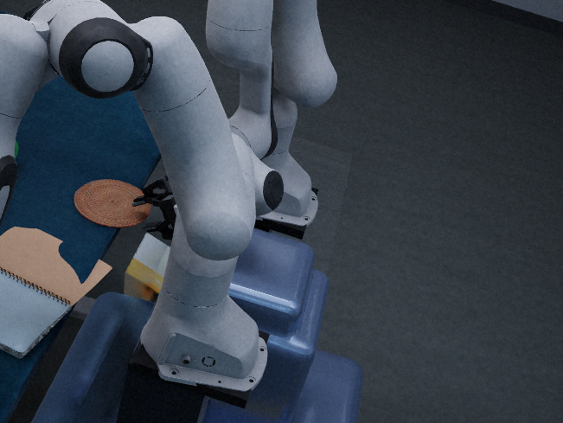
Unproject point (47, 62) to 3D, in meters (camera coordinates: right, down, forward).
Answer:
(-0.306, -0.194, 1.232)

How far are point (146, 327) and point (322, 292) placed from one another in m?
0.452

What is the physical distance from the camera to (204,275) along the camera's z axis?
1493 millimetres

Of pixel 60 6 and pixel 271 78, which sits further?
pixel 271 78

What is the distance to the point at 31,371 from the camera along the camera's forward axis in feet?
5.081

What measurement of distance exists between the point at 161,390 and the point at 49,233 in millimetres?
402

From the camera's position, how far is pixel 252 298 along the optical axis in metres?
1.785

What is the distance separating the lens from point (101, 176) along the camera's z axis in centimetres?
200.0

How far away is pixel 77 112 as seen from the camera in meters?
2.168

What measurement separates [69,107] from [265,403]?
0.823 metres

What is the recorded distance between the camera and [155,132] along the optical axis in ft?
4.426

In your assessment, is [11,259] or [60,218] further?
[60,218]

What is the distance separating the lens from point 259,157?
1754 mm

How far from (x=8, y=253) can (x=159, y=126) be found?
56.3 cm

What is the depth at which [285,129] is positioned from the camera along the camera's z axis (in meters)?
1.915

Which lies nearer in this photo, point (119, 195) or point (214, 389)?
point (214, 389)

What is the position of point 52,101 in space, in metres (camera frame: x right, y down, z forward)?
(-0.528, -0.253, 2.180)
